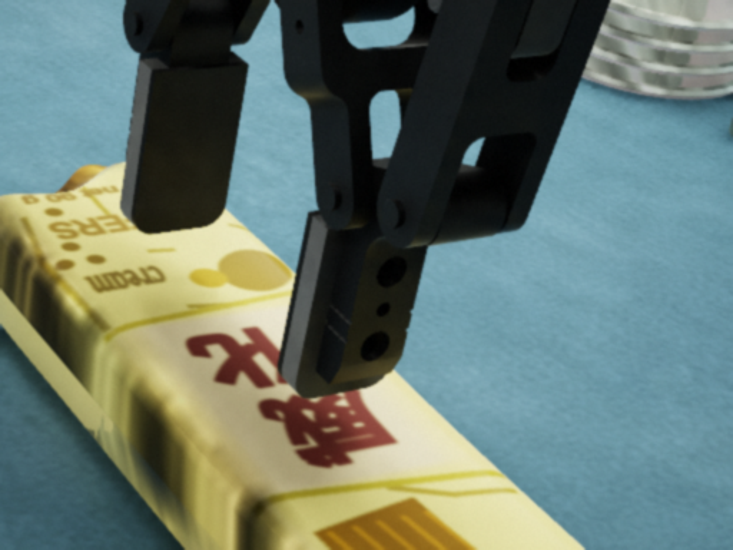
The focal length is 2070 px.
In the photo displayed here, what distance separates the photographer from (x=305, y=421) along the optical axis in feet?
1.332

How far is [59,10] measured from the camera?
0.625 meters

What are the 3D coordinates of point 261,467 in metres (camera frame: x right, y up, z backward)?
(-0.020, -0.036, -0.389)

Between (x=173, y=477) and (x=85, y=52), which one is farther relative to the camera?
(x=85, y=52)

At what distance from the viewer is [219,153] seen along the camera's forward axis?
433mm

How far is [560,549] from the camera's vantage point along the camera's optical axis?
0.385 meters

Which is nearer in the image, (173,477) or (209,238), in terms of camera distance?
(173,477)

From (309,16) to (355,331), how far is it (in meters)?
0.060

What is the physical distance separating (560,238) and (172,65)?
6.52 inches

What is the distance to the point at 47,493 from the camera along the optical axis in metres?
0.410

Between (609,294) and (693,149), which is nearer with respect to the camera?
(609,294)

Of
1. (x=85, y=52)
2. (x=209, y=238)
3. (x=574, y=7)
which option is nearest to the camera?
(x=574, y=7)

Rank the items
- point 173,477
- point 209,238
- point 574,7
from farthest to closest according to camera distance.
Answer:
point 209,238 > point 173,477 > point 574,7

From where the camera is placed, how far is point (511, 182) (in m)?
0.354

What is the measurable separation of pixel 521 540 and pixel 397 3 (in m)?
0.102

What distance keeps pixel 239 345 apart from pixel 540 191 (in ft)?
0.561

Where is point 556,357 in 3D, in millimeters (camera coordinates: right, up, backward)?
(45, -20, -495)

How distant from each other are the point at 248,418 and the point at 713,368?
14.8 cm

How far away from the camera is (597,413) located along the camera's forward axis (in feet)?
1.562

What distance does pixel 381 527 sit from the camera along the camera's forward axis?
1.246ft

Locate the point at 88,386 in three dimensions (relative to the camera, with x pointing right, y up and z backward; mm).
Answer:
(-57, -23, -423)

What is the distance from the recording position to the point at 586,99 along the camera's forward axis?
640 millimetres
